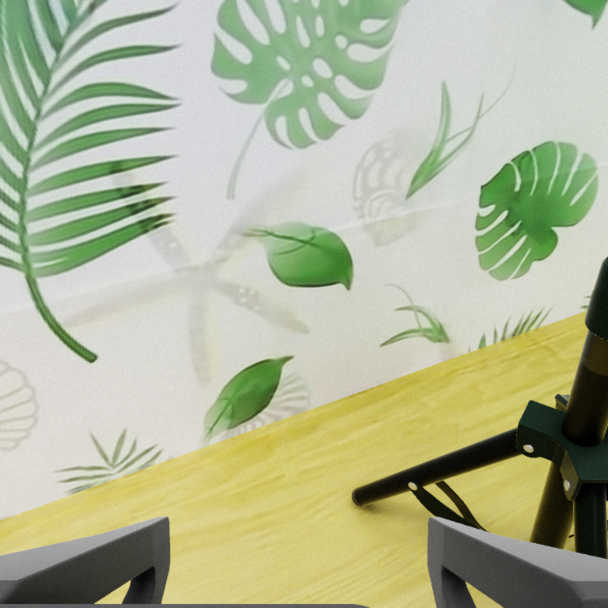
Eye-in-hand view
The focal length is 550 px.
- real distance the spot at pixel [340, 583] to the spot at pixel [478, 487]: 0.153 m
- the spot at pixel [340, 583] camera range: 0.439 m
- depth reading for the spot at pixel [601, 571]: 0.082 m
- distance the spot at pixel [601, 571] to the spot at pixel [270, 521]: 0.441 m
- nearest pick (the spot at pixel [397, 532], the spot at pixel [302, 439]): The spot at pixel [397, 532]
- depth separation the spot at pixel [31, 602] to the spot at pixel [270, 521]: 0.410 m
